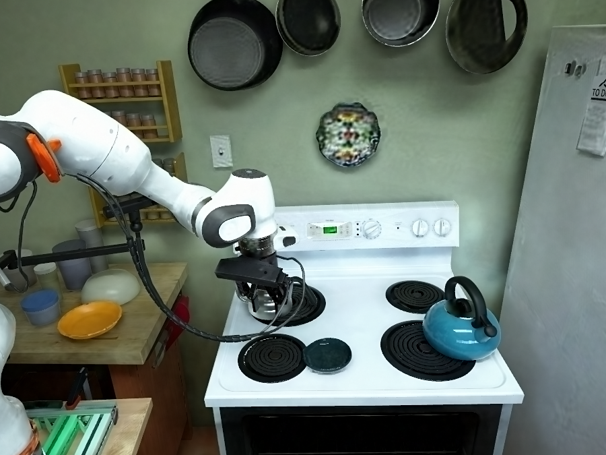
(1) What is the depth value of the teal blue kettle near (488, 331), in m? Roughly is fine. Just the number.
Solution: 1.0
(2) How far is the upturned pale bowl near (112, 284) from me, looking through this camera, in m? Roughly is fine. Just the number.
Solution: 1.4
(3) Which of these is closer to the viewer: the tub near (47, 307) or pixel (1, 398)?
Solution: pixel (1, 398)
(4) Would you say pixel (77, 392) is behind pixel (100, 318), depth-wise, from the camera's view? Yes or no?
Solution: No.
(5) Estimate how far from the lens the small dark teal dish near (327, 358) is. Measure in m. Roughly is fine. Just the number.
Solution: 1.2
